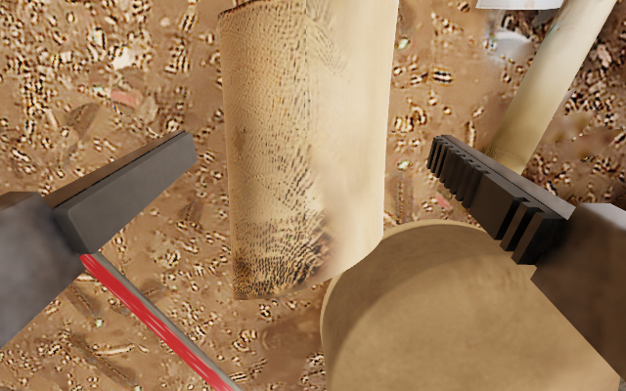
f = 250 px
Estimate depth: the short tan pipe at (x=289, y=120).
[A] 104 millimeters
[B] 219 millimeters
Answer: [A]
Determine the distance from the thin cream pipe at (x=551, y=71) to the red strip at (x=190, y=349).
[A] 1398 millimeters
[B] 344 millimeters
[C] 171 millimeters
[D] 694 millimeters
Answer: [B]
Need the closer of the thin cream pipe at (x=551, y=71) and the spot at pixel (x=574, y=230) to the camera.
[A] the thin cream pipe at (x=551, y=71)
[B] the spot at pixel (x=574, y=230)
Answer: [B]
